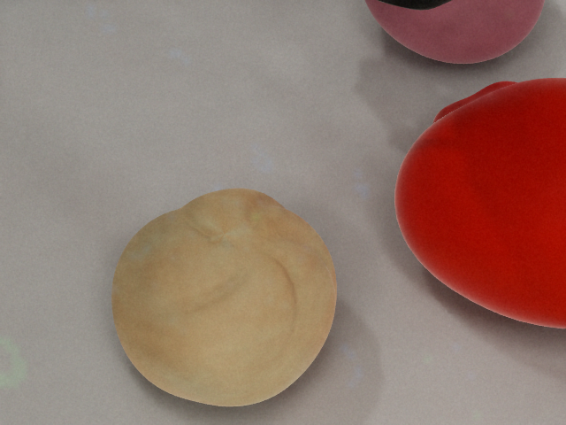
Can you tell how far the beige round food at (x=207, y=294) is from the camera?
About 32.7 centimetres
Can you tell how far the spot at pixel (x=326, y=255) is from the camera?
About 35.2 centimetres
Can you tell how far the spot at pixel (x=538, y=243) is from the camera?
About 33.9 centimetres
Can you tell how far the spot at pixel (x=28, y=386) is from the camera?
About 36.8 centimetres
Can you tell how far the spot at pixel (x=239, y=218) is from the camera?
About 34.0 centimetres
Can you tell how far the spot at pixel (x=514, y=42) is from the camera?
About 44.8 centimetres
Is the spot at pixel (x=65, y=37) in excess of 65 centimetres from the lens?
No
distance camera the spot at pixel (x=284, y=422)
About 35.9 centimetres
